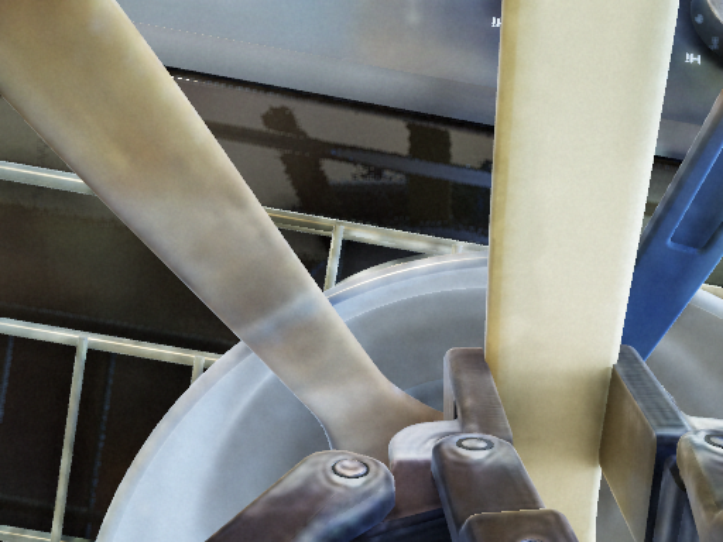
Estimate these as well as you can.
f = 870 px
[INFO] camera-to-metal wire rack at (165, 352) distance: 32 cm
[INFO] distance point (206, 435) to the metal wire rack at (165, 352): 10 cm
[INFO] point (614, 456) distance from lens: 15 cm
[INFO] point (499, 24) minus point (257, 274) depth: 17 cm
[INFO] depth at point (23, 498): 34 cm
